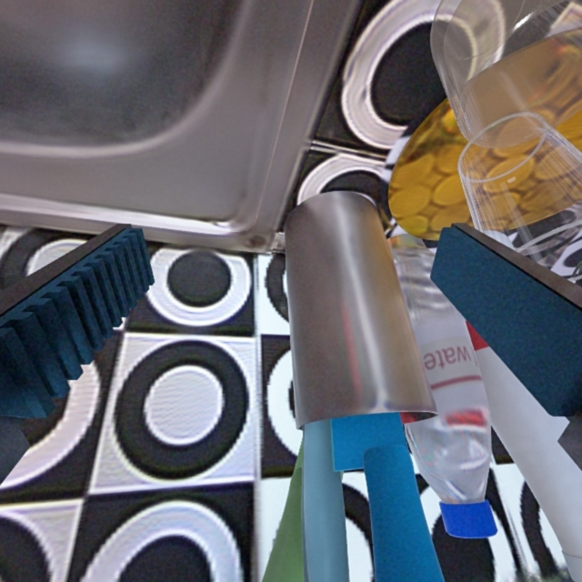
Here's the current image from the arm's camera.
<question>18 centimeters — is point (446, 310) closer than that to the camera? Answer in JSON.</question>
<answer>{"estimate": false}</answer>
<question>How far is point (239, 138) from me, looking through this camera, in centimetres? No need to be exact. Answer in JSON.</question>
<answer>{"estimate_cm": 20}</answer>
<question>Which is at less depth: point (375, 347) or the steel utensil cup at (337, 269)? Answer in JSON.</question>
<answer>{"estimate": "point (375, 347)"}</answer>
